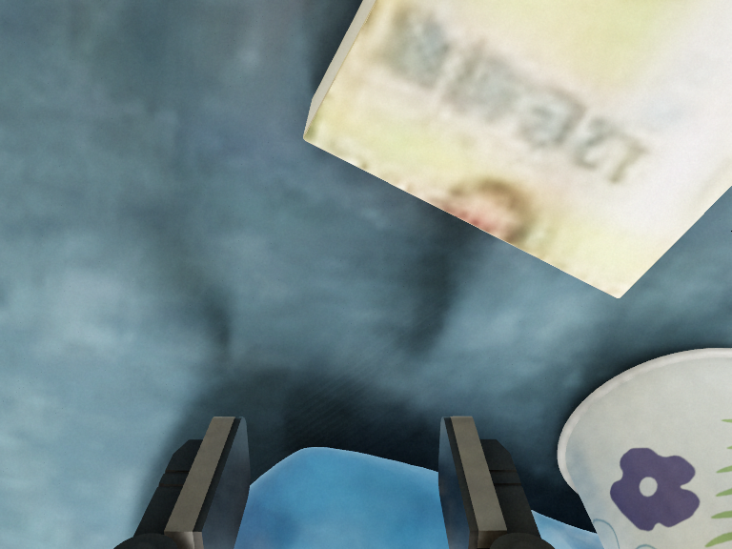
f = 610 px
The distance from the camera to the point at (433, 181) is 11.0 centimetres.
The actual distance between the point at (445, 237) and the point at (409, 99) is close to 4.7 centimetres.
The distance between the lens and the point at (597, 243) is 11.8 centimetres.
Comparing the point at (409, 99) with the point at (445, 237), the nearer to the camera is the point at (409, 99).
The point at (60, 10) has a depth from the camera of 11.3 centimetres.
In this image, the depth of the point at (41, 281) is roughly 14.8 centimetres.
